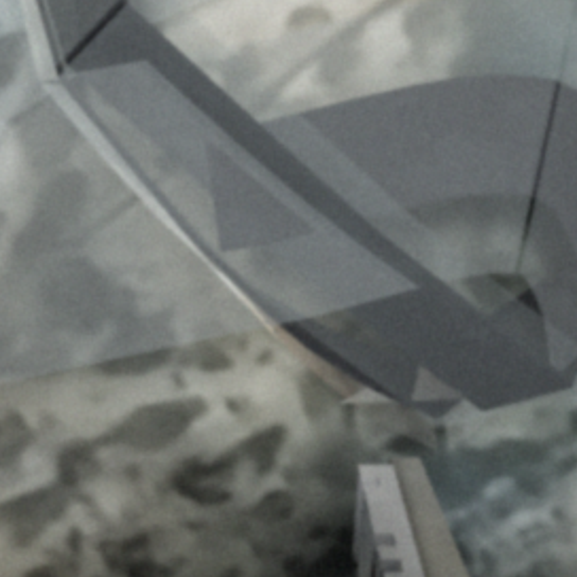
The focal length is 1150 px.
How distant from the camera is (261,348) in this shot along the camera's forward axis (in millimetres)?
333

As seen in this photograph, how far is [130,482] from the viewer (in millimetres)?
350

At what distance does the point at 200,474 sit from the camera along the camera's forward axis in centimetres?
34.9

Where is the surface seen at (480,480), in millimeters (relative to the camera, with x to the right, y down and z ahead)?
(55, 55, 349)

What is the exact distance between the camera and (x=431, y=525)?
5.01 inches

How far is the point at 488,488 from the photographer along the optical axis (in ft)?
1.149

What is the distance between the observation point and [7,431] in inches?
13.51

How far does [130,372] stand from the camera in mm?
336

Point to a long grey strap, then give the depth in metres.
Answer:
(217, 181), 0.229 metres

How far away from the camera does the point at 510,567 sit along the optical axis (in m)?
0.361
